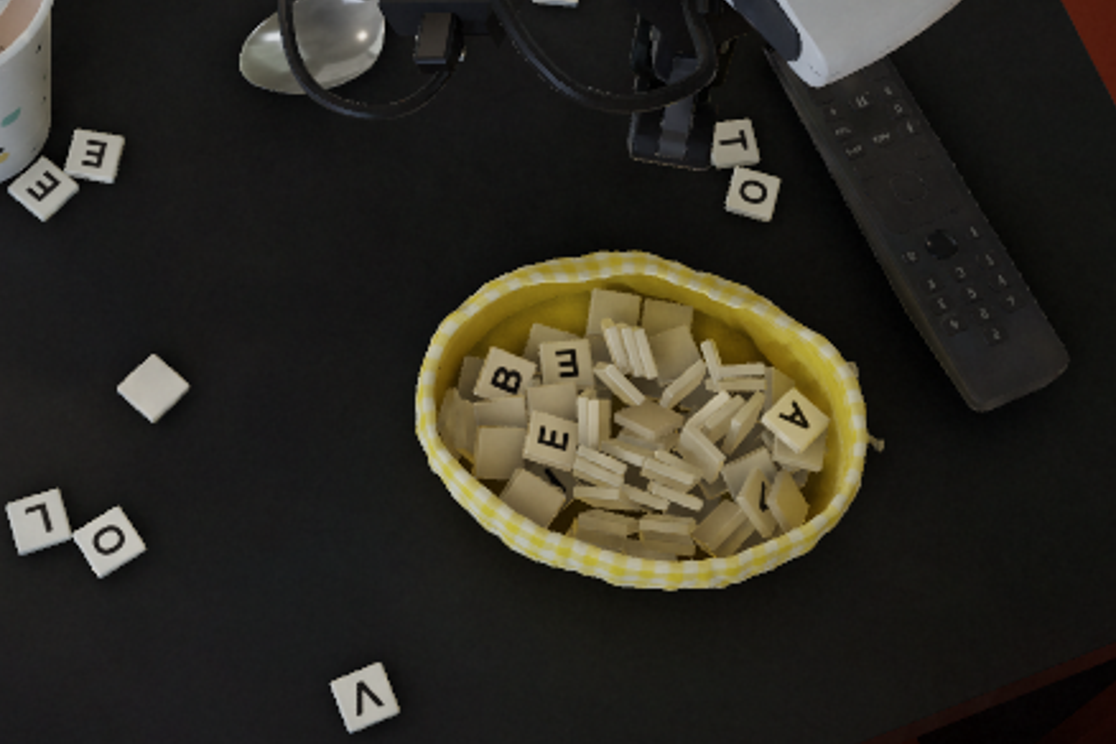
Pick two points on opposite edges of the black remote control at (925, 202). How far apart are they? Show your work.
Real size ≈ 4.5 cm
Edges: (866, 238), (962, 180)
Size in pixels = √((962 - 866)² + (238 - 180)²) = 112 px
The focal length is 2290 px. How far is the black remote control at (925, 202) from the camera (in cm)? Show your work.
Depth = focal length × real size / size in pixels = 2290 × 4.5 / 112 = 92.0 cm
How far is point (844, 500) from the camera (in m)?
0.81
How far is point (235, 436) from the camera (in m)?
0.84
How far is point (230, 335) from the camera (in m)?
0.85
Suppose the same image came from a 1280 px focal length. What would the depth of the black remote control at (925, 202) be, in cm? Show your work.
Depth = focal length × real size / size in pixels = 1280 × 4.5 / 112 = 51.4 cm
